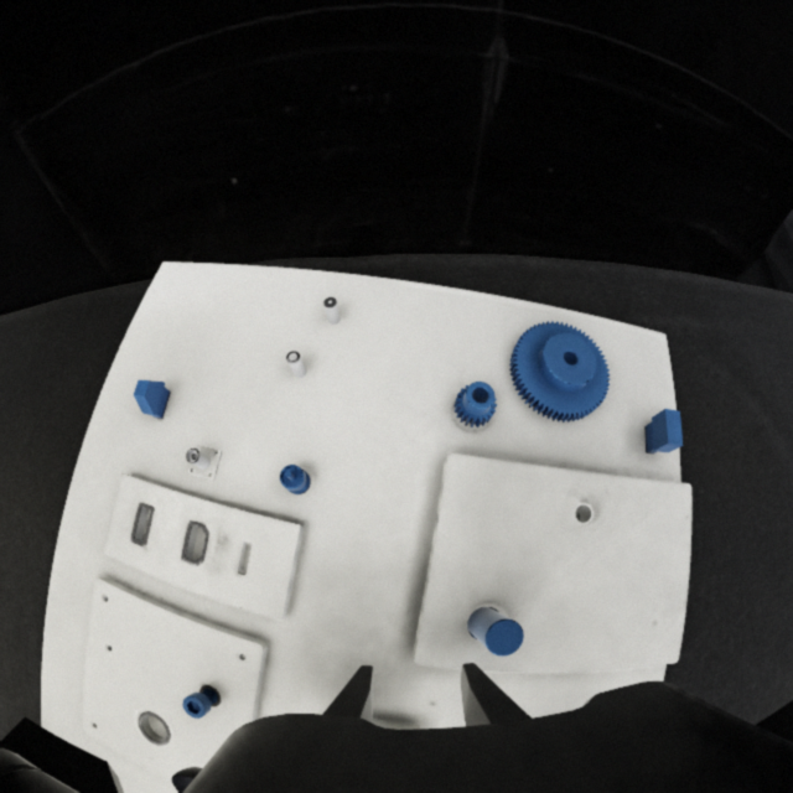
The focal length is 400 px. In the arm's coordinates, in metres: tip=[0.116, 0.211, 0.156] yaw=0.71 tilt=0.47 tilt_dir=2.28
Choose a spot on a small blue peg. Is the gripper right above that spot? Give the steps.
Small blue peg: pixel (191, 705)
Spot straight below the gripper: (410, 639)
Gap right in the picture ≈ -0.106 m
Gap up in the picture ≈ -0.042 m
Picture right, in the arm's axes = (cos(yaw), sin(yaw)) = (cos(0.71), sin(0.71)) = (0.758, 0.652)
Picture up, in the arm's axes = (-sin(yaw), cos(yaw)) = (-0.652, 0.758)
Move = gap right × picture right + gap up × picture up = -0.106 × (0.758, 0.652) + (-0.042) × (-0.652, 0.758) = (-0.053, -0.101) m
Goal = tip + move = (0.116, 0.211) + (-0.053, -0.101) = (0.063, 0.110) m
Distance to move = √((-0.053)² + (-0.101)²) = 0.114 m
Lined up (within 0.02 m)? 0.114 ≥ 0.02, so no
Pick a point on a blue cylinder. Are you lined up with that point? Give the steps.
Blue cylinder: pixel (498, 627)
Spot straight below the gripper: (410, 639)
Gap right in the picture ≈ 0.032 m
Gap up in the picture ≈ 0.014 m
Picture right, in the arm's axes = (cos(yaw), sin(yaw)) = (cos(0.71), sin(0.71)) = (0.758, 0.652)
Picture up, in the arm's axes = (-sin(yaw), cos(yaw)) = (-0.652, 0.758)
Move = gap right × picture right + gap up × picture up = 0.032 × (0.758, 0.652) + 0.014 × (-0.652, 0.758) = (0.015, 0.031) m
Goal = tip + move = (0.116, 0.211) + (0.015, 0.031) = (0.131, 0.242) m
Distance to move = √(0.015² + 0.031²) = 0.034 m
Lined up (within 0.02 m)? 0.034 ≥ 0.02, so no
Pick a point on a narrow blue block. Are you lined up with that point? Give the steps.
Narrow blue block: pixel (148, 403)
Spot straight below the gripper: (410, 639)
Gap right in the picture ≈ -0.149 m
Gap up in the picture ≈ 0.116 m
Picture right, in the arm's axes = (cos(yaw), sin(yaw)) = (cos(0.71), sin(0.71)) = (0.758, 0.652)
Picture up, in the arm's axes = (-sin(yaw), cos(yaw)) = (-0.652, 0.758)
Move = gap right × picture right + gap up × picture up = -0.149 × (0.758, 0.652) + 0.116 × (-0.652, 0.758) = (-0.189, -0.009) m
Goal = tip + move = (0.116, 0.211) + (-0.189, -0.009) = (-0.073, 0.202) m
Distance to move = √((-0.189)² + (-0.009)²) = 0.189 m
Lined up (within 0.02 m)? 0.189 ≥ 0.02, so no
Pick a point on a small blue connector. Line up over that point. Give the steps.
Small blue connector: pixel (297, 483)
Spot straight below the gripper: (410, 639)
Gap right in the picture ≈ -0.056 m
Gap up in the picture ≈ 0.077 m
Picture right, in the arm's axes = (cos(yaw), sin(yaw)) = (cos(0.71), sin(0.71)) = (0.758, 0.652)
Picture up, in the arm's axes = (-sin(yaw), cos(yaw)) = (-0.652, 0.758)
Move = gap right × picture right + gap up × picture up = -0.056 × (0.758, 0.652) + 0.077 × (-0.652, 0.758) = (-0.093, 0.022) m
Goal = tip + move = (0.116, 0.211) + (-0.093, 0.022) = (0.023, 0.233) m
Distance to move = √((-0.093)² + 0.022²) = 0.096 m
Lined up to begin with (within 0.02 m)? 0.096 ≥ 0.02, so no
